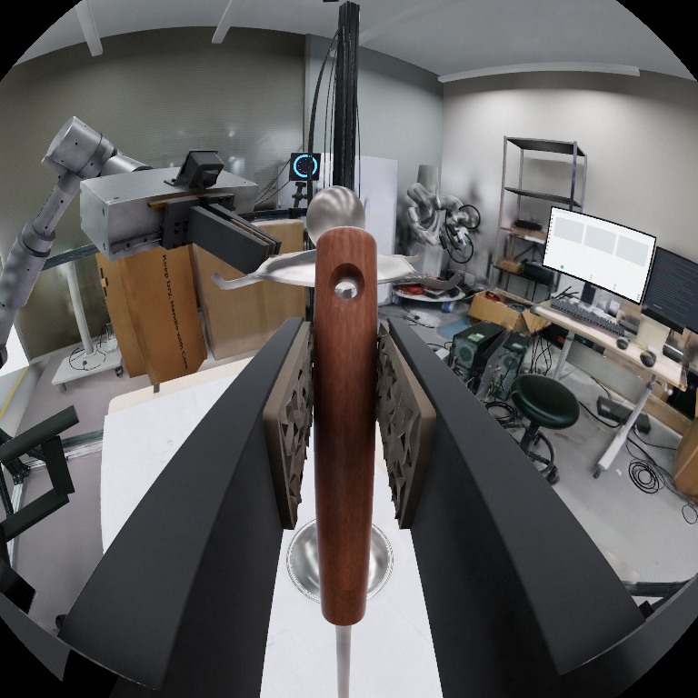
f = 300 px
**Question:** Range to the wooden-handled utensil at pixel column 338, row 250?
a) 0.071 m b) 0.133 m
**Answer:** a) 0.071 m

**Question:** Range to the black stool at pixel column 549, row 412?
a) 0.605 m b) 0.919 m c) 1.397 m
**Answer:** b) 0.919 m

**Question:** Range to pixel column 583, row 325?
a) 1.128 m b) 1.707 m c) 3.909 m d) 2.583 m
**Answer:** a) 1.128 m

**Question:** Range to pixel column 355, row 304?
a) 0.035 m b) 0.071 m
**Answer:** b) 0.071 m

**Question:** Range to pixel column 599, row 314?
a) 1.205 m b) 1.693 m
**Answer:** a) 1.205 m

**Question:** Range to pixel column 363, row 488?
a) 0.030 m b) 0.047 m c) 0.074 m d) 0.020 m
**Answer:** c) 0.074 m

